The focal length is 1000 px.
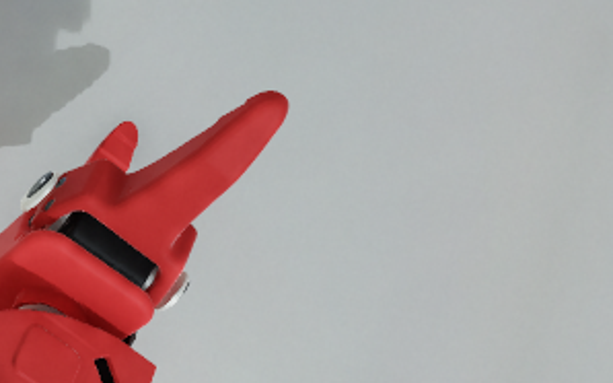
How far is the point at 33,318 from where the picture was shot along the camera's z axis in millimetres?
289

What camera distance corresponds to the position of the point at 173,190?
0.282 metres

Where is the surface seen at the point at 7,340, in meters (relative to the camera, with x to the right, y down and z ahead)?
(-0.086, 0.043, 0.280)

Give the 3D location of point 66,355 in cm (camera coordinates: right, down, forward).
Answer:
(-7.1, 4.9, 29.1)

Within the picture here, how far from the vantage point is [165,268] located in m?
0.302

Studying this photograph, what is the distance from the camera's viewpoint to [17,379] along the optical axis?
27.7 cm

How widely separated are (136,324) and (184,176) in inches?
2.30

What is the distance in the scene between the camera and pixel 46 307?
302mm

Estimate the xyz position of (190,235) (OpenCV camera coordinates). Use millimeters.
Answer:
(-37, 14, 310)

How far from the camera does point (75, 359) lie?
29.2 cm

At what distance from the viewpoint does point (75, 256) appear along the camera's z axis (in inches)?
11.50

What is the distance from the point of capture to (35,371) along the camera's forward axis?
0.281m

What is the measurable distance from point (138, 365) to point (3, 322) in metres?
0.048

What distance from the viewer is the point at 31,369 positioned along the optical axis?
0.280 m
